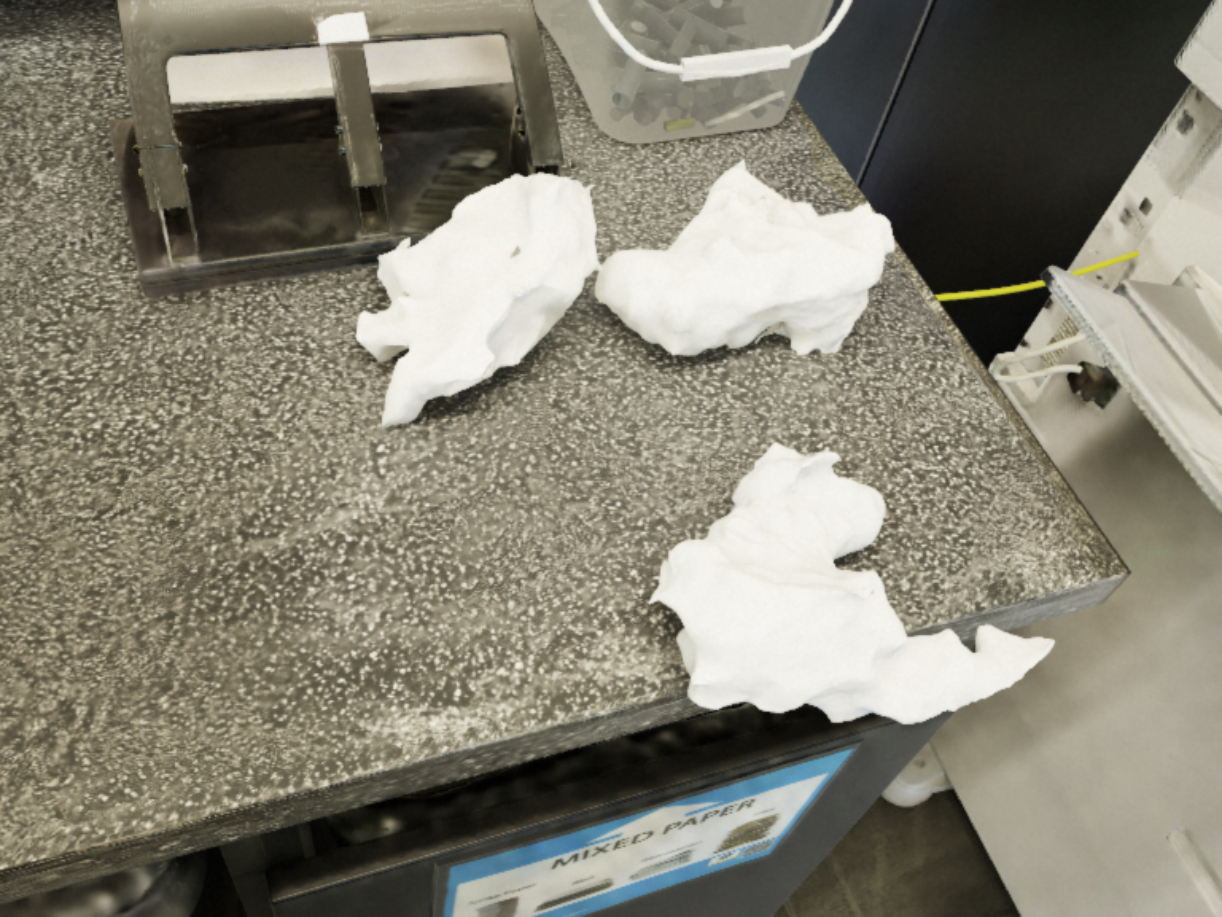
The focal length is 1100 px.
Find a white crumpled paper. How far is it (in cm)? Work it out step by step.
Pixel: (786, 534)
Opposite edges: (709, 530), (929, 718)
Apparent size = sqrt((929 - 709)**2 + (718 - 530)**2) = 289 px
True size ~ 13.2 cm
Depth = focal length * true size / apparent size = 1100 * 13.2 / 289 = 50.2 cm
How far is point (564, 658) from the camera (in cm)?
52.0
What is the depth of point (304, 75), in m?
0.762
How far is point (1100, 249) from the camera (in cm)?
104.9
